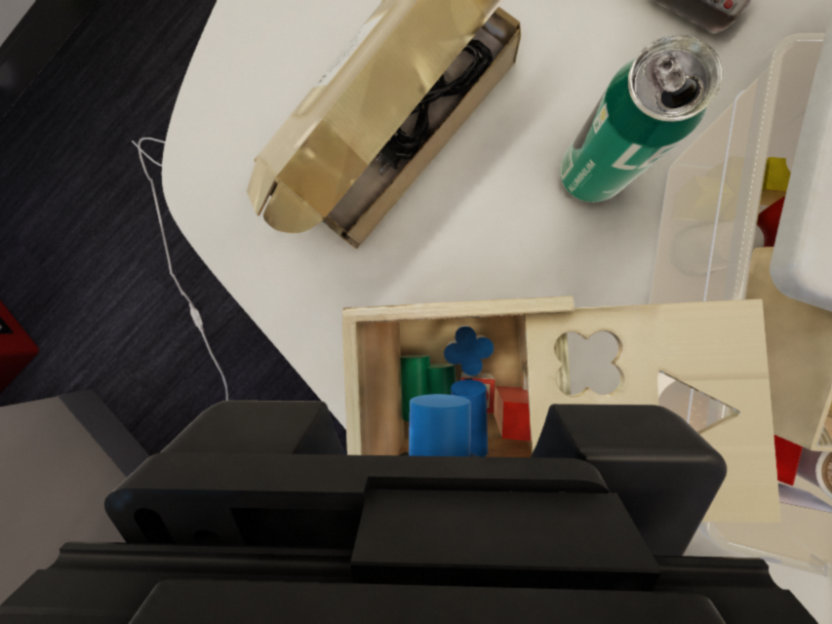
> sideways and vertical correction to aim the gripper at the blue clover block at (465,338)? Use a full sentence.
Relative to where the gripper currently aims, the blue clover block at (465,338) lies 24 millimetres right and 2 millimetres up.
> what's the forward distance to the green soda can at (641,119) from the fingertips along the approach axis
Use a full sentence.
The forward offset of the green soda can at (641,119) from the gripper's fingertips along the approach axis is 122 millimetres.
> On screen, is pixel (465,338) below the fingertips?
No.
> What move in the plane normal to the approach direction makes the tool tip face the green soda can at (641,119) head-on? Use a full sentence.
Lining up the fingers on the green soda can at (641,119) means moving them 129 millimetres right and 165 millimetres up.
